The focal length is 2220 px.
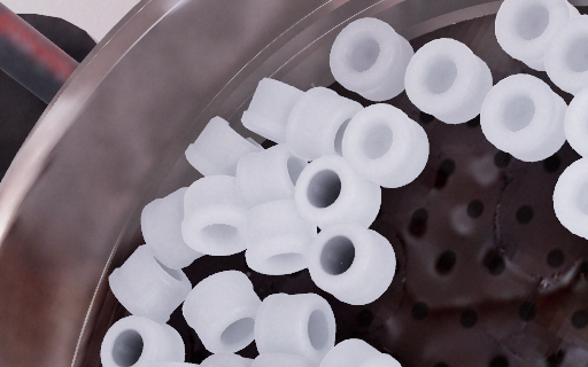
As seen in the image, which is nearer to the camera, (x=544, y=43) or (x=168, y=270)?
(x=544, y=43)

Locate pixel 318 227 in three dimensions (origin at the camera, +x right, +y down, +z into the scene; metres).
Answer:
(0.008, 0.014, 0.706)

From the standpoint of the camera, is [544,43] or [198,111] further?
[198,111]

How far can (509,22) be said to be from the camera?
0.670m

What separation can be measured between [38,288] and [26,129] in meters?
0.167

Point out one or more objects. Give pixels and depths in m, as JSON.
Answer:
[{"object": "white cap", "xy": [363, 256], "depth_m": 0.672}]

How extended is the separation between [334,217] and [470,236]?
42 millimetres

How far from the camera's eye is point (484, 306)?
665 millimetres

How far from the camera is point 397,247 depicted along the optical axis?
68.7cm

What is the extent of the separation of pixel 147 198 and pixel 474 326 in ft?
0.411

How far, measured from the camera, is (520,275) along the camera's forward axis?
26.02 inches

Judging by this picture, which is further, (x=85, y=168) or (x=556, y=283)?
(x=85, y=168)

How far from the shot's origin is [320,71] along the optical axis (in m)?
0.717

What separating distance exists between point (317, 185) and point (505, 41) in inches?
3.00

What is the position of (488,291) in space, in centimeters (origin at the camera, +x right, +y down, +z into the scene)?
(5.8, 3.3, 66.5)

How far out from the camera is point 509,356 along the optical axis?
2.149 ft

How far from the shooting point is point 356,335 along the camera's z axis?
2.251ft

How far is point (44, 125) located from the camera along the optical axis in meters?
0.682
